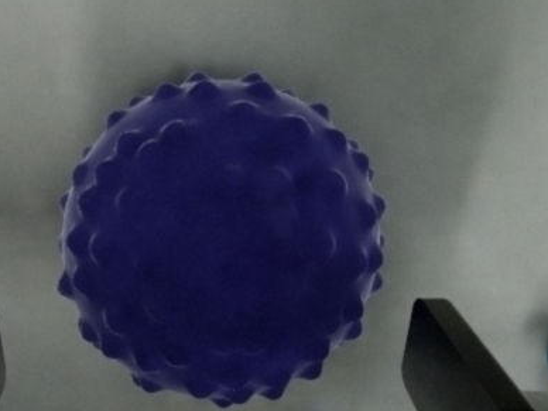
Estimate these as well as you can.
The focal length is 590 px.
I'd like to know the width of the purple ball.
Answer: roughly 74 mm
Give me the depth of the purple ball.
Answer: 117 mm from the camera.
